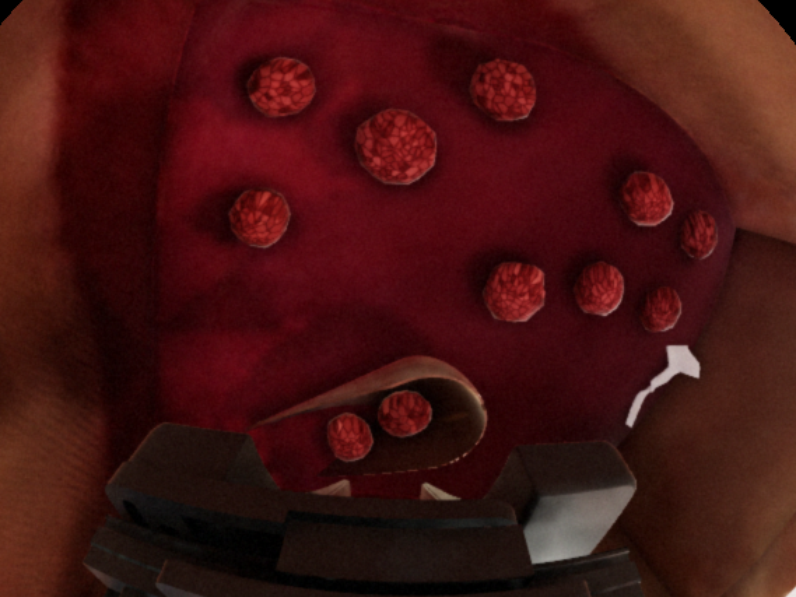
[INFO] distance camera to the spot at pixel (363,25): 10.1 cm
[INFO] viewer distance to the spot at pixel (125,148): 9.1 cm
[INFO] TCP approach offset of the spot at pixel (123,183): 0.9 cm
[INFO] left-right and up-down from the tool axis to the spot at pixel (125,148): Left 10.0 cm; up 15.6 cm
